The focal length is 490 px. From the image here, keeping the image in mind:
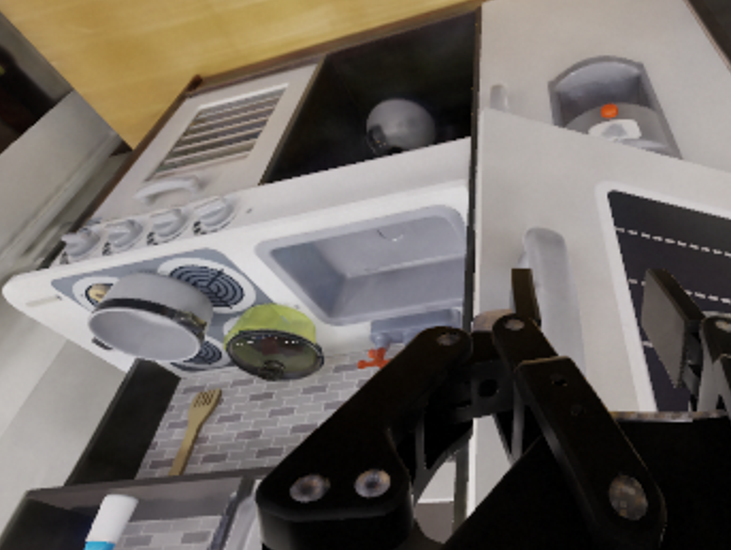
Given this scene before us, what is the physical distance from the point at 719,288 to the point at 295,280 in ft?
1.66

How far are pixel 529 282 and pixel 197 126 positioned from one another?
888 millimetres

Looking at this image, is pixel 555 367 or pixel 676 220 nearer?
pixel 555 367

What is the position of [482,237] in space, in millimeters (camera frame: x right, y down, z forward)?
(62, -20, 247)

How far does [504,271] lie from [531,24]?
56.3cm

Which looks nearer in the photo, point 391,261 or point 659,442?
point 659,442

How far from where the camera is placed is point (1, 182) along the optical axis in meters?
1.14

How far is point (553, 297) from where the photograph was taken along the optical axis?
7.62 inches

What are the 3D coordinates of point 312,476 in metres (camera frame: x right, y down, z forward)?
(-0.007, 0.031, 0.087)

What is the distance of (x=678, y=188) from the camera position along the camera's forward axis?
29.4cm

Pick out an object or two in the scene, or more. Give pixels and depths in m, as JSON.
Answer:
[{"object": "sink basin", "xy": [335, 269], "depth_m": 0.751}, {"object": "grey pot", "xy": [171, 314], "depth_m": 0.668}, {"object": "oven door", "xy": [199, 154], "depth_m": 0.853}, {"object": "wooden spatula", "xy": [201, 401], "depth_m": 0.880}, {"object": "grey toy kettle", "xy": [408, 111], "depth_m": 0.881}, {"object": "lime green pot", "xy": [282, 314], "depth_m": 0.698}]

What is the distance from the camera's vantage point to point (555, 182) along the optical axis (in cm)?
28.0

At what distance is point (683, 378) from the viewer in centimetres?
12.4

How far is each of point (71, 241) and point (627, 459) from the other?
0.82 metres

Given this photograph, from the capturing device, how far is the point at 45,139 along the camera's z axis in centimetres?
122.2

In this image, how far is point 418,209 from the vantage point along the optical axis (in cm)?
52.2

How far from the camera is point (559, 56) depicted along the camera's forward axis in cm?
56.0

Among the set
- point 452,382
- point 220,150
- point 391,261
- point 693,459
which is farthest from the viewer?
point 220,150
